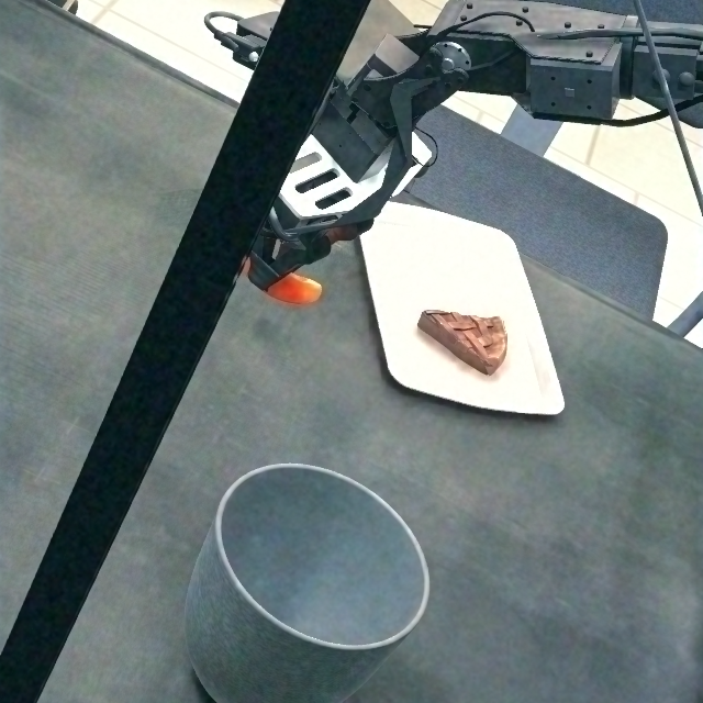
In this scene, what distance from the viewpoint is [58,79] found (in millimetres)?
1240

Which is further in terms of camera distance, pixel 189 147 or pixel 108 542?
pixel 189 147

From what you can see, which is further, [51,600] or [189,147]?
[189,147]

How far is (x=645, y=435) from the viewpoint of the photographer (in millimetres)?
1211

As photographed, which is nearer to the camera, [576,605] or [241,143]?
[241,143]

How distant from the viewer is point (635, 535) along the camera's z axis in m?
1.121

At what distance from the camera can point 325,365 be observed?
1.120 m

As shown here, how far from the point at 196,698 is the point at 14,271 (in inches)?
13.49

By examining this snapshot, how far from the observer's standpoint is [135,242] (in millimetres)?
1135

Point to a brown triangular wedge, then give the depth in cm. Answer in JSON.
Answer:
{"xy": [480, 333], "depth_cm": 119.1}

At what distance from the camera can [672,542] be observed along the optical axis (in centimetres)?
113.3

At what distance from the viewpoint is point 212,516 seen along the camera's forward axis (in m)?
0.974

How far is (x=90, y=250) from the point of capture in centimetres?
110.8

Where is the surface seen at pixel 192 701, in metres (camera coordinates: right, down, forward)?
(-0.089, 0.195, 0.870)

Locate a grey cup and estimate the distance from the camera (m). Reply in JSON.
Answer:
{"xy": [324, 542], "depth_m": 0.907}

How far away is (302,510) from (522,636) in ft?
0.654

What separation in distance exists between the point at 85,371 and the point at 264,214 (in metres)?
0.581

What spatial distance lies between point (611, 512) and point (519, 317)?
7.74 inches

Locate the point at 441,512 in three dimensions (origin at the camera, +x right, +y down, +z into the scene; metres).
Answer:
(0.061, 0.109, 1.058)
